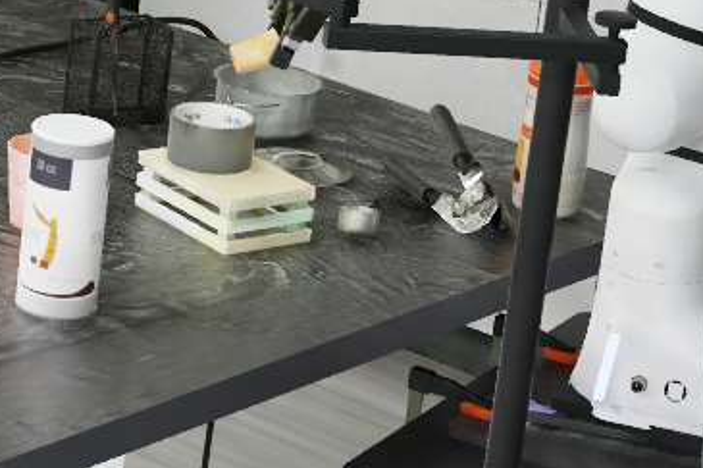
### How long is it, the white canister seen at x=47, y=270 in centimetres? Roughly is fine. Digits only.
17

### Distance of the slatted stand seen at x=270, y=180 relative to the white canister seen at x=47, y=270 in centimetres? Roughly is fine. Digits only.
36

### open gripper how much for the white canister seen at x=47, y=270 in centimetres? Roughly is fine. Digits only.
8

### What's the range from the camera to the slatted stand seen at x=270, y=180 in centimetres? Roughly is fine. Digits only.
377

